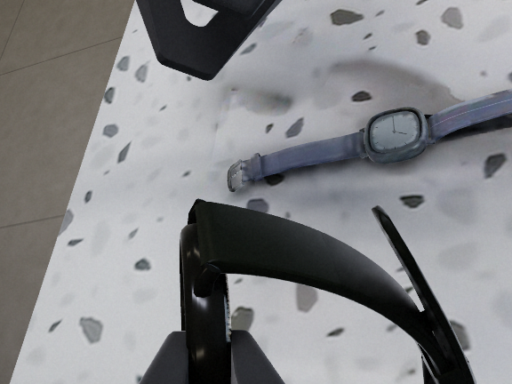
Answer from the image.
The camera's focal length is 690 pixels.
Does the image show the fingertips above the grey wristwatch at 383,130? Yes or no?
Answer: No.
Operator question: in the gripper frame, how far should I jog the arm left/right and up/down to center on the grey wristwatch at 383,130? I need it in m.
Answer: Shift 0.097 m right and 0.071 m down.
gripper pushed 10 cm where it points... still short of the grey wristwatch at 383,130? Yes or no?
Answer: yes
